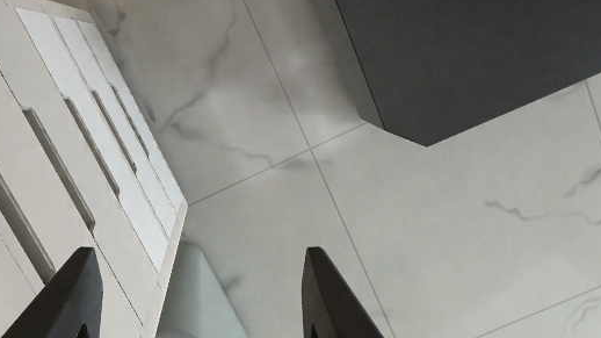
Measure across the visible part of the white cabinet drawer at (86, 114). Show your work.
Actual size ≈ 41.6 cm
Opposite edges: (30, 10), (163, 257)
Apparent size = √((163 - 30)² + (257 - 10)²) = 281 px
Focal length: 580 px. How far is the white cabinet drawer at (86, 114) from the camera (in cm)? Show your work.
Depth = focal length · actual size / apparent size = 580 · 41.6 / 281 = 85.9 cm
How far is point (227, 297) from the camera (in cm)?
142.7
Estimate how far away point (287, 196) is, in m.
1.36
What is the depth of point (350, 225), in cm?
138.1
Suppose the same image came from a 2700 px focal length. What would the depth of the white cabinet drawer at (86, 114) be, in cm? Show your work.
Depth = focal length · actual size / apparent size = 2700 · 41.6 / 281 = 399.7 cm
